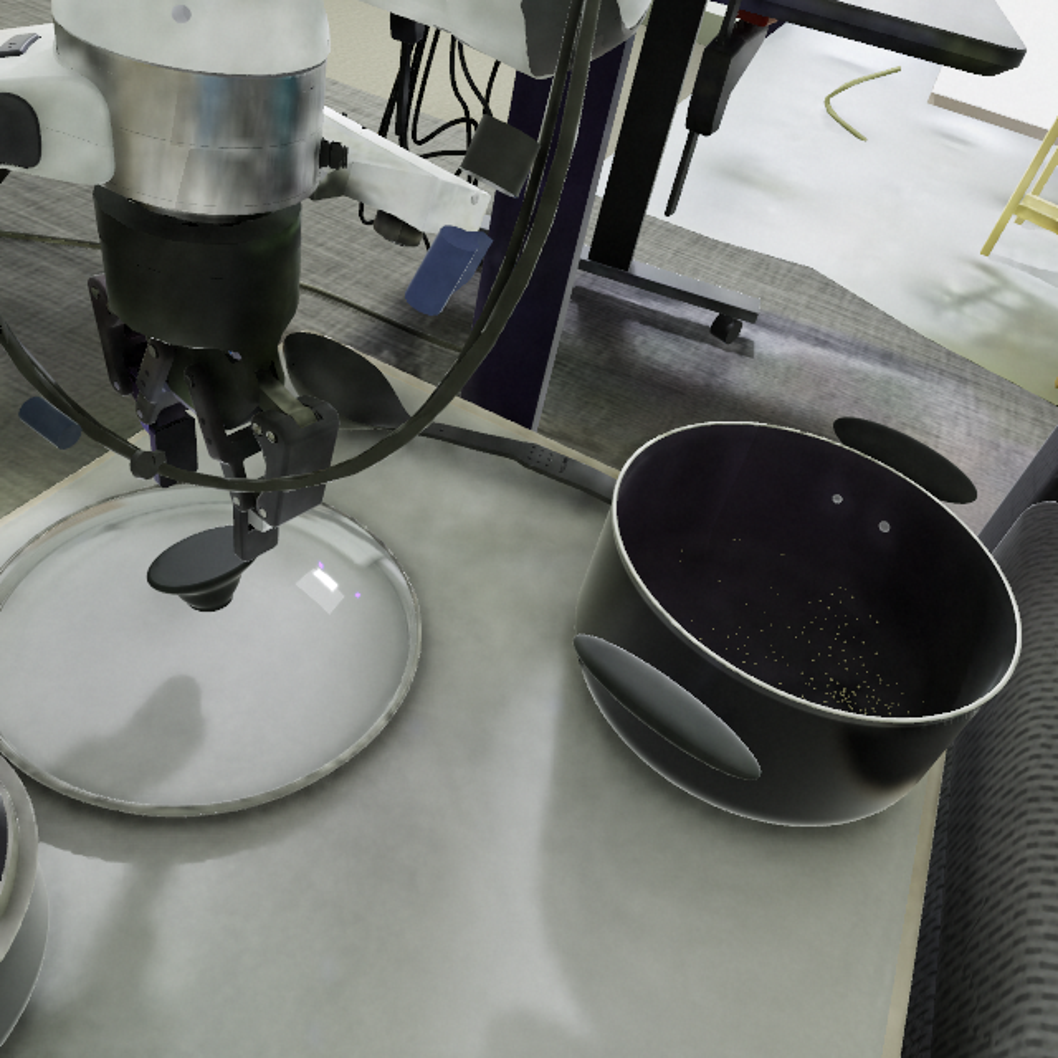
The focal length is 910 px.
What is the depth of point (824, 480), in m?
0.586
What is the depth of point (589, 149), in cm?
77.7
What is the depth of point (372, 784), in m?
0.458
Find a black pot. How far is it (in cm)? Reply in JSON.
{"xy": [713, 622], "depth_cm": 58.7}
